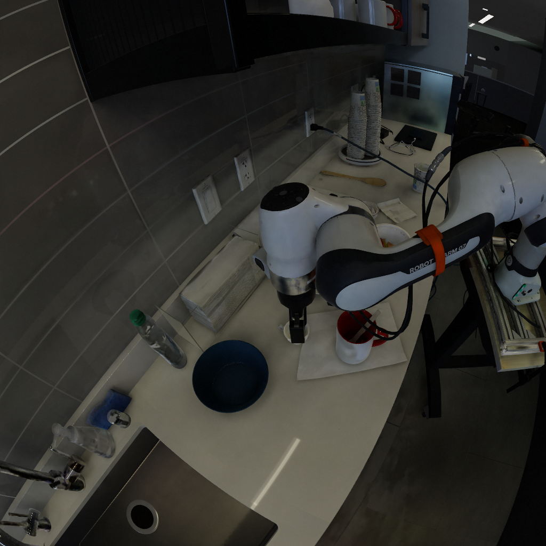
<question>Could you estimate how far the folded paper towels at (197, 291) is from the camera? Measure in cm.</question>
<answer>Roughly 66.1 centimeters.</answer>
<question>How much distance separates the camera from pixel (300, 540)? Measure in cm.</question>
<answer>I'd estimate 36.7 centimeters.</answer>
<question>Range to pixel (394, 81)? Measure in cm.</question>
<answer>140.9 centimeters from the camera.</answer>
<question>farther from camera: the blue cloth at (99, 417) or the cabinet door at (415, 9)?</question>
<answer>The cabinet door.</answer>
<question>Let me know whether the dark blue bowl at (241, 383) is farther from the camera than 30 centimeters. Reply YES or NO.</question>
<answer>YES</answer>
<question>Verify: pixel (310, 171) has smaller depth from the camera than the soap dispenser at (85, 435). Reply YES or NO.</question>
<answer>NO</answer>
